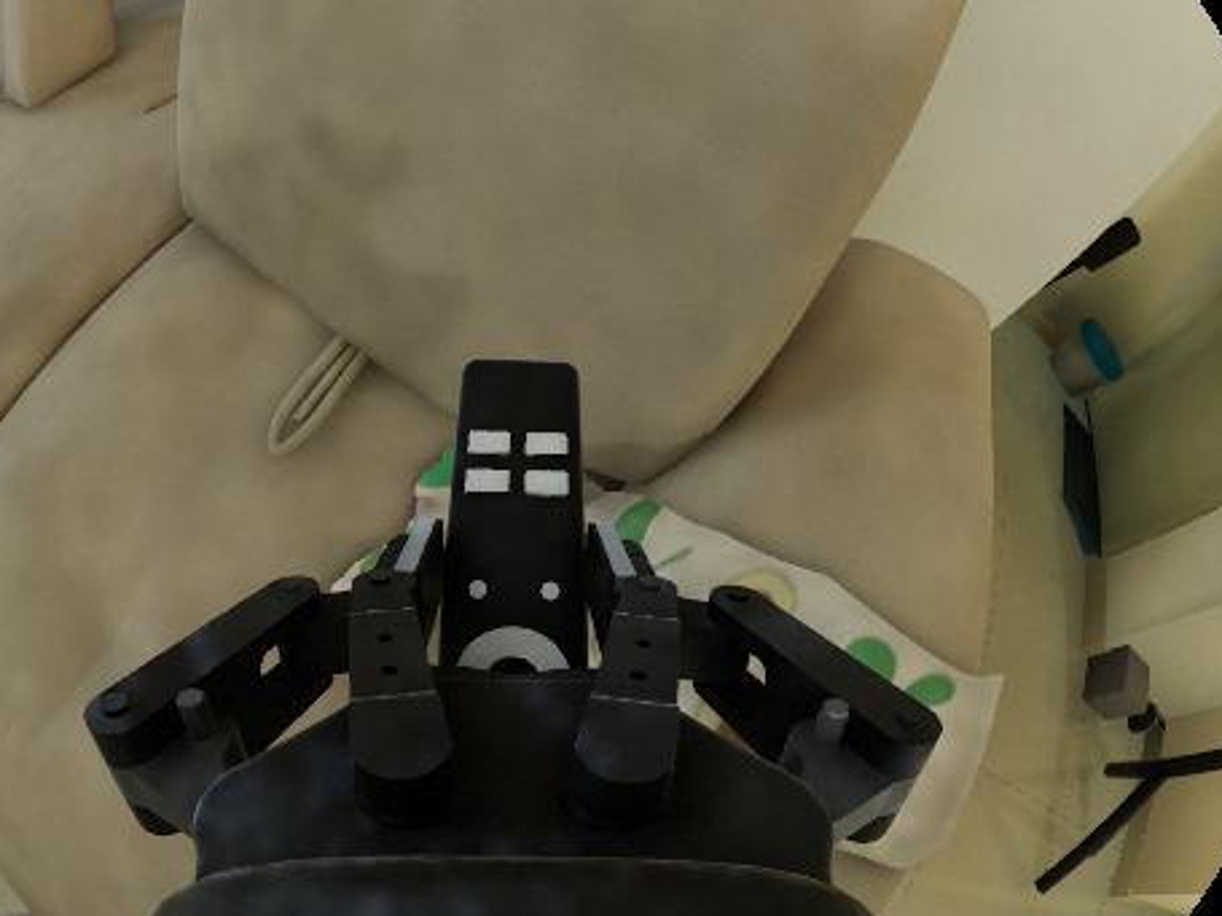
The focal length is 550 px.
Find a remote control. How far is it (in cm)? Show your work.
Position in the image: (506, 586)
Endpoints: (449, 517), (584, 517)
Apparent size = 584 - 449 = 135 px
True size: about 4.0 cm
Depth = focal length * true size / apparent size = 550 * 4.0 / 135 = 16.3 cm
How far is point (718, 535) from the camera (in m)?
0.27
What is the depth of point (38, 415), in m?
0.35
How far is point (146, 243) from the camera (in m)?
0.46
